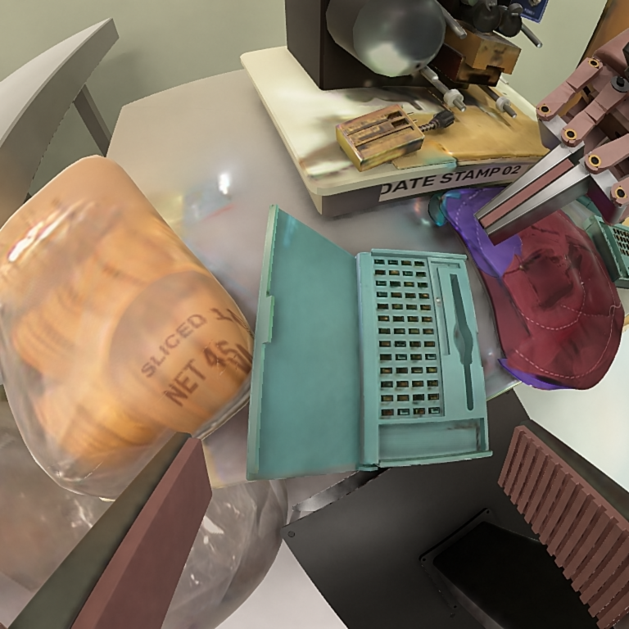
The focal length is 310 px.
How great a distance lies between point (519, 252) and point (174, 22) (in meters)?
0.77

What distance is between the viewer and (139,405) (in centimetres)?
8.8

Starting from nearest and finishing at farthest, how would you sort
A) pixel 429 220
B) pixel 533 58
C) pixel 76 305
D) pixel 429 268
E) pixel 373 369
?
1. pixel 76 305
2. pixel 373 369
3. pixel 429 268
4. pixel 429 220
5. pixel 533 58

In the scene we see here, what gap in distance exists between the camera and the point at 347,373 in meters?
0.15

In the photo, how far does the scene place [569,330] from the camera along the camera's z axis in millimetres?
170

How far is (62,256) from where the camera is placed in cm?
9.9

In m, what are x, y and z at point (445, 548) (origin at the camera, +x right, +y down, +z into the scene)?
(0.252, 0.452, 0.445)

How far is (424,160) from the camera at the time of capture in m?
0.15

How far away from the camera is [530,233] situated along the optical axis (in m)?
0.20

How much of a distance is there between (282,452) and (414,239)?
162 mm

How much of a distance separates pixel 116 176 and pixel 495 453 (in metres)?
0.72

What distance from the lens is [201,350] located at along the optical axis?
93 mm

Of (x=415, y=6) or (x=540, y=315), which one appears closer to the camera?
(x=415, y=6)

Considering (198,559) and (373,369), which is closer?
(373,369)

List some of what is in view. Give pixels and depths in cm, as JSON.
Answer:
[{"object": "teal grid type tray", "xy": [597, 231], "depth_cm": 19.8}, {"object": "brass type holder", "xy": [369, 150], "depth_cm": 13.8}]

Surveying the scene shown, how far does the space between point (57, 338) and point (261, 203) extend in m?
0.17

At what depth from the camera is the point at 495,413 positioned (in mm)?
558

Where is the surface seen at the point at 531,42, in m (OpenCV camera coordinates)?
(0.710, -0.890, 0.557)
